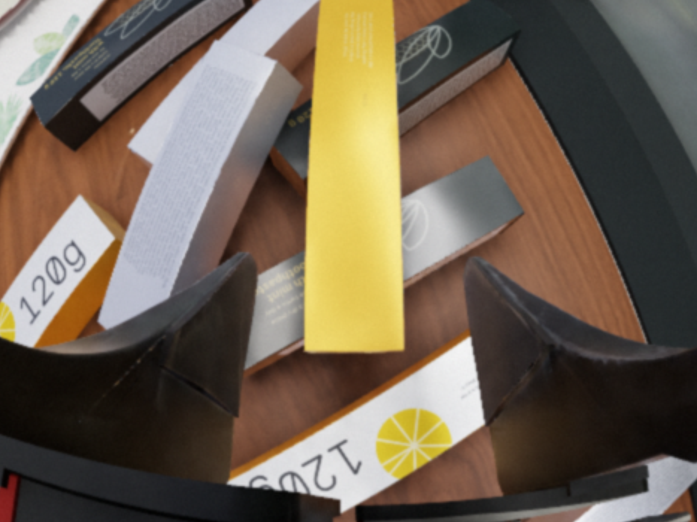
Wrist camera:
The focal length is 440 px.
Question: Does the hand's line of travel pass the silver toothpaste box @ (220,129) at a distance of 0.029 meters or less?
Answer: No.

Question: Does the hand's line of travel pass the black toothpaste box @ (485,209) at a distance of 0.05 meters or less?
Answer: No.

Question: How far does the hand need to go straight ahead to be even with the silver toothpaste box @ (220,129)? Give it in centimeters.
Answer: Close to 7.9 centimeters.

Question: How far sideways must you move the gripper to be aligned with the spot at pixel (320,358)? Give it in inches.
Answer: Estimate: 1.1 inches to the left.

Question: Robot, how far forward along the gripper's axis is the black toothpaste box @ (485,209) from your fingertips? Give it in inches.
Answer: Close to 2.5 inches.

